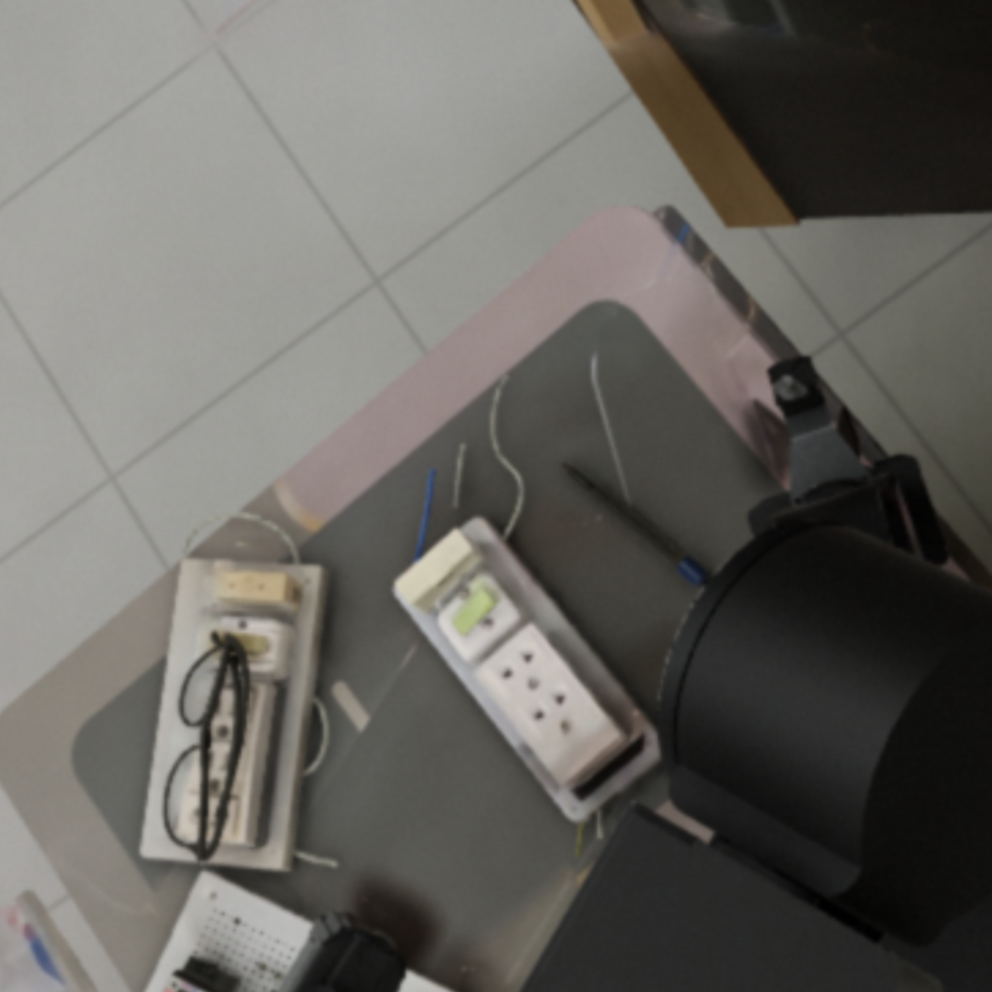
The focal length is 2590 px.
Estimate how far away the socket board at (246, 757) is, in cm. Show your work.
Real size ≈ 19.9 cm
Opposite edges: (239, 865), (259, 562)
Apparent size = √((259 - 239)² + (865 - 562)²) = 304 px
Depth = focal length × real size / apparent size = 2590 × 19.9 / 304 = 169.5 cm
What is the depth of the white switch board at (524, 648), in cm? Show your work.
Real size ≈ 7.7 cm
Opposite edges: (469, 688), (567, 619)
Apparent size = √((567 - 469)² + (688 - 619)²) = 120 px
Depth = focal length × real size / apparent size = 2590 × 7.7 / 120 = 166.2 cm
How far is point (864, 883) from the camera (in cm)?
88.4
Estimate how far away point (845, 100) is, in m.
1.997
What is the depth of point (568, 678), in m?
1.601
